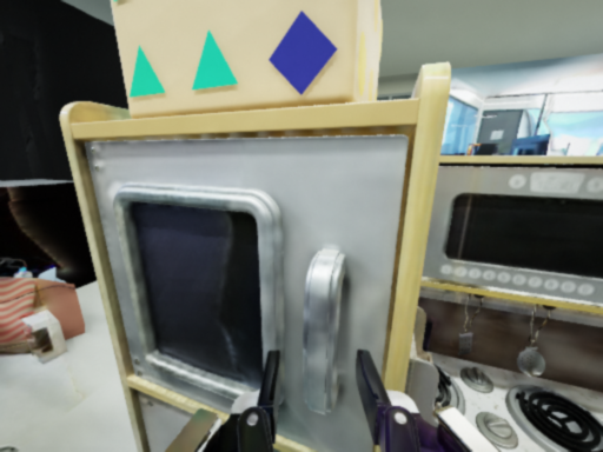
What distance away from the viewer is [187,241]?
0.184 meters

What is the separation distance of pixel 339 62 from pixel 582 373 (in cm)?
70.4

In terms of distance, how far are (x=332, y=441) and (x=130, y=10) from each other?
347mm

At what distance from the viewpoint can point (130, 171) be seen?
0.187 m

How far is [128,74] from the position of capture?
0.179 meters

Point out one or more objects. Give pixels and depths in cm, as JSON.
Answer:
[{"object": "hanging utensil", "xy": [531, 372], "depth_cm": 41.9}, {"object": "small carton", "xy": [46, 333], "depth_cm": 118.0}, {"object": "hob knob", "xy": [502, 432], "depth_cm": 36.9}]

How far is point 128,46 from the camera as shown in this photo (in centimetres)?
17.3

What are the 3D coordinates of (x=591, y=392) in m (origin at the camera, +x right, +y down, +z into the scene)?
(0.542, 0.311, 0.448)

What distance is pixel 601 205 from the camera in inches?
10.87

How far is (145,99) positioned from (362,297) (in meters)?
0.210

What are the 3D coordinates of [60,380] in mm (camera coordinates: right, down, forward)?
(-1100, 708, 1095)

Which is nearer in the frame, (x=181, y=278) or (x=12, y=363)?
(x=181, y=278)

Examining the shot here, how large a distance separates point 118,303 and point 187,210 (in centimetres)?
15.4

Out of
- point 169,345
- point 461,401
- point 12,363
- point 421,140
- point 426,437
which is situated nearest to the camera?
point 426,437

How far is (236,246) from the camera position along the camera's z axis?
16.9cm

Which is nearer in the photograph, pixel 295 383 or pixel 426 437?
pixel 426 437

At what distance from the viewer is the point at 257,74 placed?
0.146 meters

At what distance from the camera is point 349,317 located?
0.153 metres
